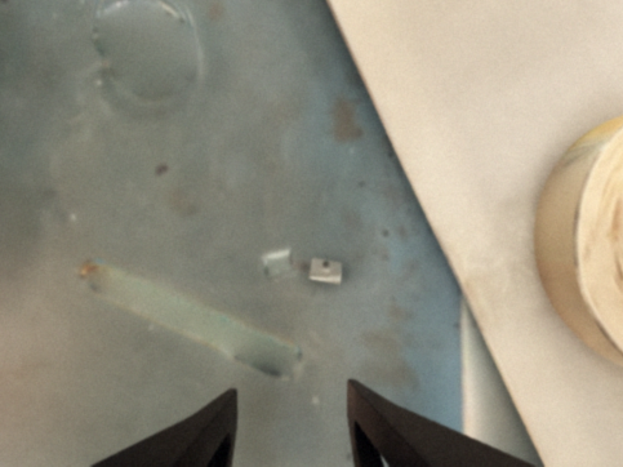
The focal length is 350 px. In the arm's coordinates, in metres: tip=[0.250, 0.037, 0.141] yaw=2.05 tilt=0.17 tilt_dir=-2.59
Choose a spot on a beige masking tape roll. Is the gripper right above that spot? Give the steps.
Beige masking tape roll: pixel (622, 299)
Going straight down, the gripper lands at: (293, 344)
Offset right in the image ≈ 0.140 m
Offset up in the image ≈ 0.033 m
Image right, in the arm's axes = (cos(yaw), sin(yaw)) = (cos(2.05), sin(2.05)) = (-0.461, 0.887)
Image up, in the arm's axes = (-sin(yaw), cos(yaw)) = (-0.887, -0.461)
Move = offset right * image right + offset up * image up = 0.140 * (-0.461, 0.887) + 0.033 * (-0.887, -0.461) = (-0.094, 0.109) m
New position = tip + move = (0.250, 0.037) + (-0.094, 0.109) = (0.156, 0.146) m
Distance to move = sqrt((-0.094)^2 + 0.109^2) = 0.144 m
Lined up (within 0.02 m)? 0.144 >= 0.02, so no
